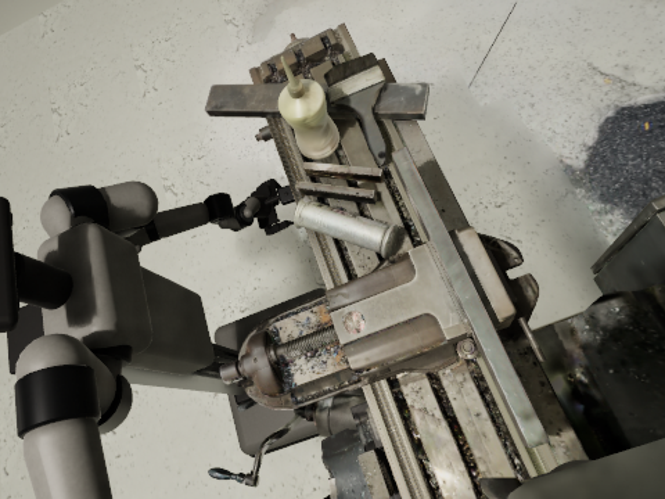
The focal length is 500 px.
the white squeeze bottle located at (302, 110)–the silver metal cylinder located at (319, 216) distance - 18.1 cm
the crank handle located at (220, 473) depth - 107.6 cm
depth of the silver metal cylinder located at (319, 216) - 86.1 cm
